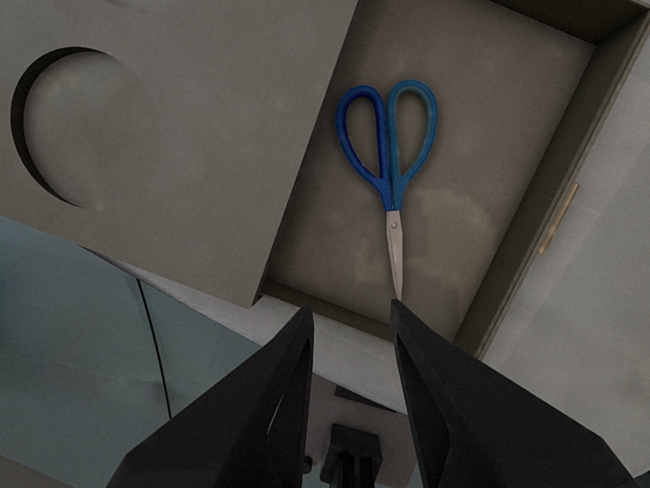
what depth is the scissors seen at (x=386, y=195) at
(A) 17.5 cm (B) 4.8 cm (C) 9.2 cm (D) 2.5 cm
A
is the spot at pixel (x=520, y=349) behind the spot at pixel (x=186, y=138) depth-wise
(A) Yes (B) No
A
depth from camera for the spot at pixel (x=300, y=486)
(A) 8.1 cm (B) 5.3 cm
A
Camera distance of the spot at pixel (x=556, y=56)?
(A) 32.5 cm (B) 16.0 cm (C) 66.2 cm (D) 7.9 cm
B
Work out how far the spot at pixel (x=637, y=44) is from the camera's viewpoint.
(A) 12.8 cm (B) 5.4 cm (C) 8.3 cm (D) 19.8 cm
A
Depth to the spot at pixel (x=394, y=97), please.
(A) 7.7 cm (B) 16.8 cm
B
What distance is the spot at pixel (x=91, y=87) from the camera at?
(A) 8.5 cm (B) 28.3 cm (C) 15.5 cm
C
